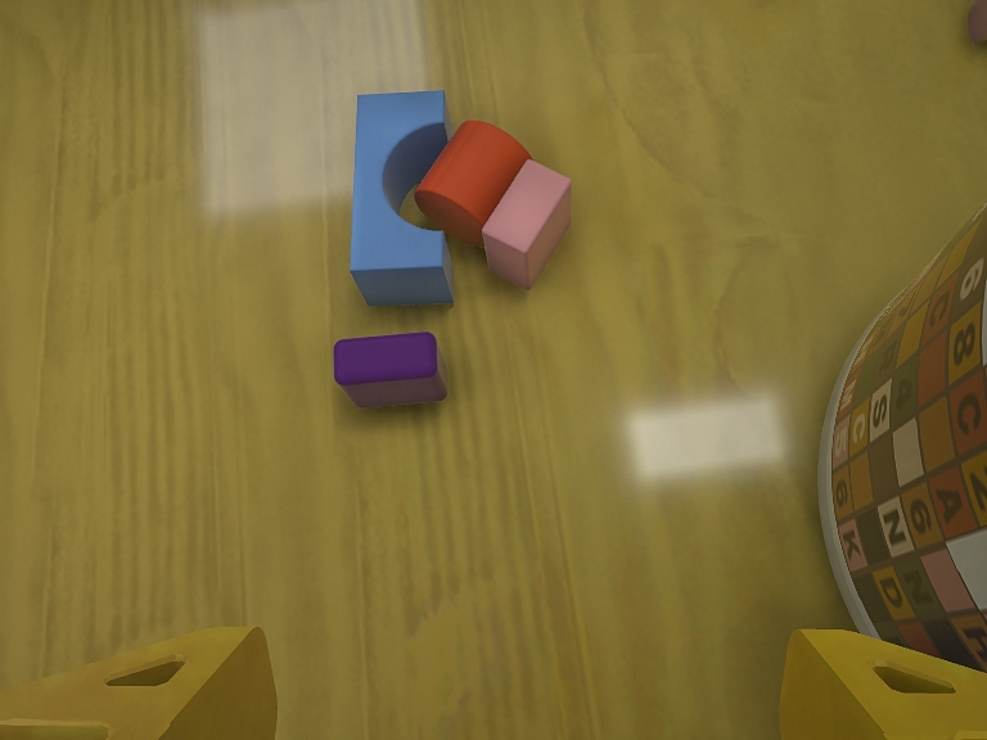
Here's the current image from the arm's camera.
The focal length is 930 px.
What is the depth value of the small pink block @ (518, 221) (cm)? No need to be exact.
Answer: around 27 centimetres
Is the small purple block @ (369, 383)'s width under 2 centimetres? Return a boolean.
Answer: false
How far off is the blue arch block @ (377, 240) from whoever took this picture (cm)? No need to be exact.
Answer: around 27 centimetres
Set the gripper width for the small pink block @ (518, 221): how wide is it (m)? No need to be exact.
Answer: around 0.04 metres
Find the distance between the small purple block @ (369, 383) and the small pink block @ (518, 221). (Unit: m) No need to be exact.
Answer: around 0.06 metres
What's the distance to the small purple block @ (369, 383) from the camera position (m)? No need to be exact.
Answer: around 0.26 metres
